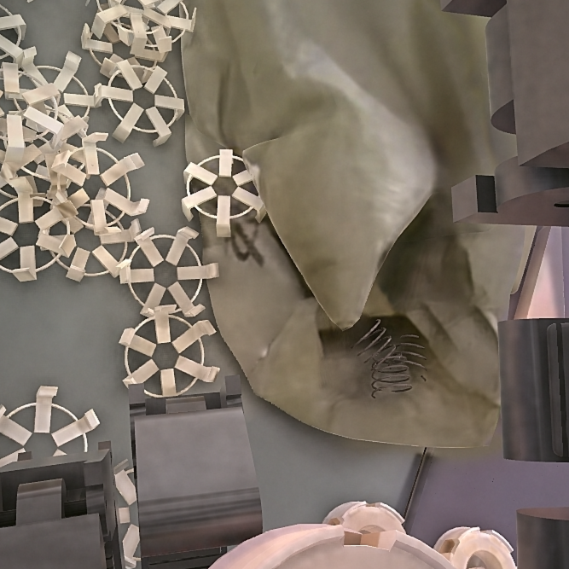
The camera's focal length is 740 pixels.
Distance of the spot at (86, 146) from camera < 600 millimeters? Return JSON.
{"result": true}
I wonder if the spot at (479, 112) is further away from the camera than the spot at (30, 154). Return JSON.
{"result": true}
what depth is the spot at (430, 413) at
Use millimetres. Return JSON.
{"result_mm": 494}
